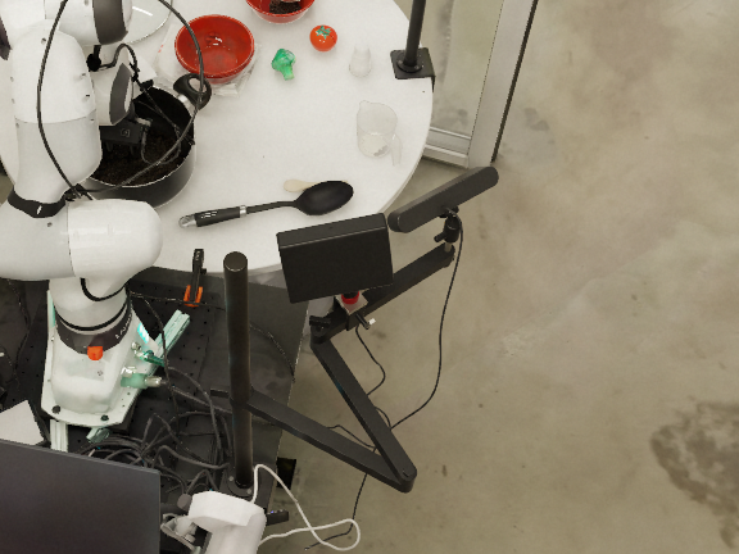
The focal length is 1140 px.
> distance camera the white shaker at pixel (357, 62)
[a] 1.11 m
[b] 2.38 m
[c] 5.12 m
b
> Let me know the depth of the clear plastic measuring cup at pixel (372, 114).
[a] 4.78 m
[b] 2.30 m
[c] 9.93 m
b
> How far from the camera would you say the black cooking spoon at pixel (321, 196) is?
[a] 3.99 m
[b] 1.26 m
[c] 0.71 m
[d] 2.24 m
d
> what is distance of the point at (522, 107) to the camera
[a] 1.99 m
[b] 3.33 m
b
